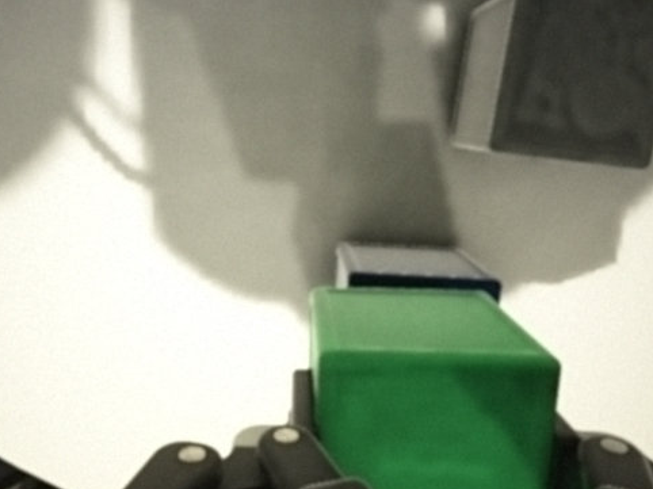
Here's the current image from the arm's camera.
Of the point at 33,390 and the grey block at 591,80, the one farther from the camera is the point at 33,390.
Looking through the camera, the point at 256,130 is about 24 cm away.
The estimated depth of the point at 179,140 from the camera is 24 cm.
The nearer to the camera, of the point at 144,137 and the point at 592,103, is the point at 592,103.
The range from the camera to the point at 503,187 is 25 cm.
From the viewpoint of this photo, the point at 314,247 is 25 cm away.
